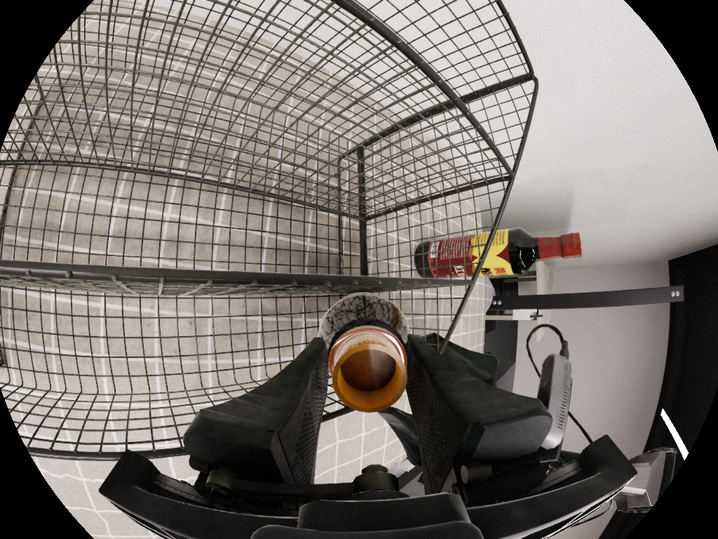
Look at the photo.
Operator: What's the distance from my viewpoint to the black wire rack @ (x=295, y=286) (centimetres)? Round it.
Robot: 9 centimetres
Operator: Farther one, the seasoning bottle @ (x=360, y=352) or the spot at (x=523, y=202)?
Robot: the spot at (x=523, y=202)
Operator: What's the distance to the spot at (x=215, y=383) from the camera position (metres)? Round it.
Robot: 0.18 metres
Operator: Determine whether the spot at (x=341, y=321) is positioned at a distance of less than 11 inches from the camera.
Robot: yep
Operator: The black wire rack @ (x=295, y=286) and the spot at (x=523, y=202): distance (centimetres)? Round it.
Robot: 97 centimetres
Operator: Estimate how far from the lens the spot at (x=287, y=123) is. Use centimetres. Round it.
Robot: 25 centimetres
